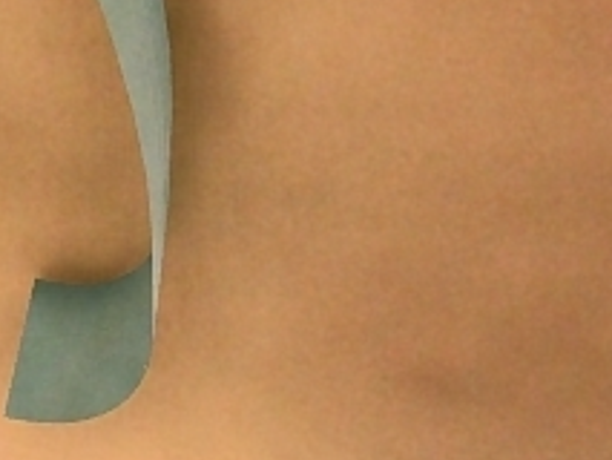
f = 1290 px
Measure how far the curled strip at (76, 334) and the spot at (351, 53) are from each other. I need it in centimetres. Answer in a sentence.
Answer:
I'd say 4.0 centimetres.
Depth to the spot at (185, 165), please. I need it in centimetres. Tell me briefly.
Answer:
12.8 centimetres from the camera.
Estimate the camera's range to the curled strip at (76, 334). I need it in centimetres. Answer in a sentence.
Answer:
It's about 13.1 centimetres away.
